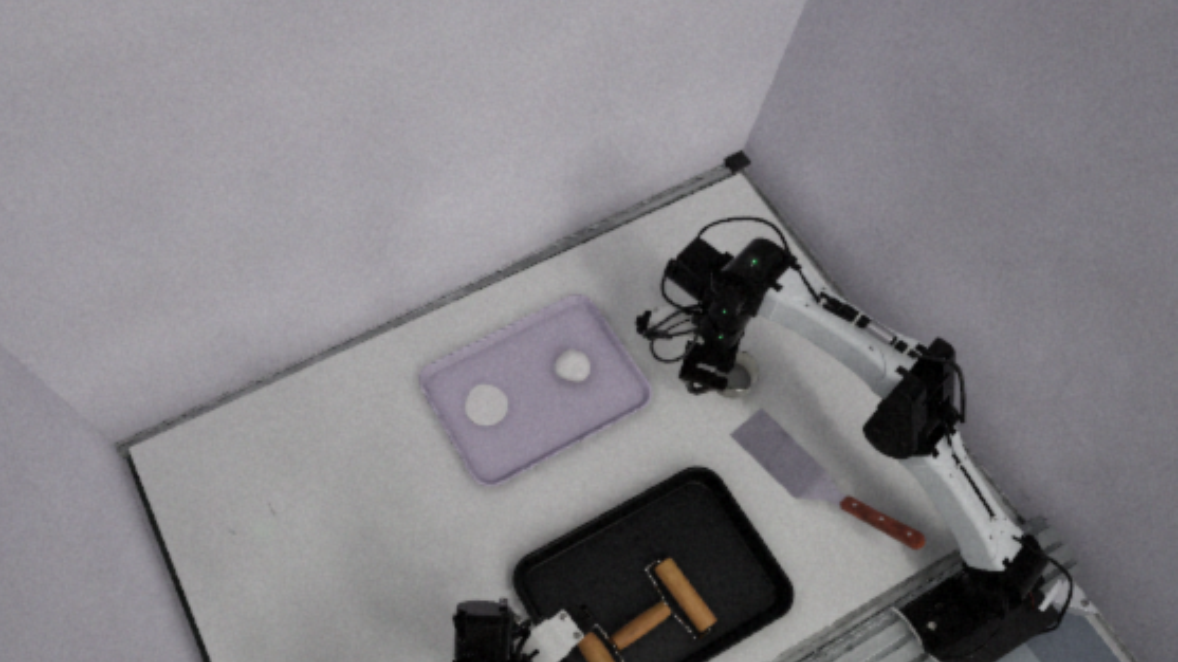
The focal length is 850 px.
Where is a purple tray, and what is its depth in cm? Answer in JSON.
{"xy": [572, 324], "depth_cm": 134.7}
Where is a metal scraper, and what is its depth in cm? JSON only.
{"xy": [781, 449], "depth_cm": 127.6}
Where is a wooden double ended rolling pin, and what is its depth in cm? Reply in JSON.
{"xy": [677, 584], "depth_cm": 116.6}
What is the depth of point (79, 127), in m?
0.79
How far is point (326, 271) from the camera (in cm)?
117.5
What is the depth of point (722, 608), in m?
1.18
